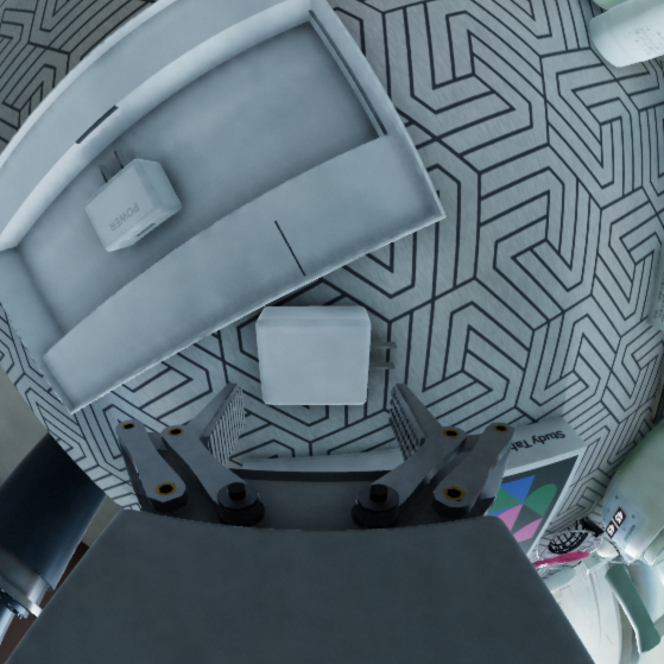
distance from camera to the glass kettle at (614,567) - 185 mm.
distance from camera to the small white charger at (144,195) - 130 mm.
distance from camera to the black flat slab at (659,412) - 226 mm.
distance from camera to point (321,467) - 215 mm.
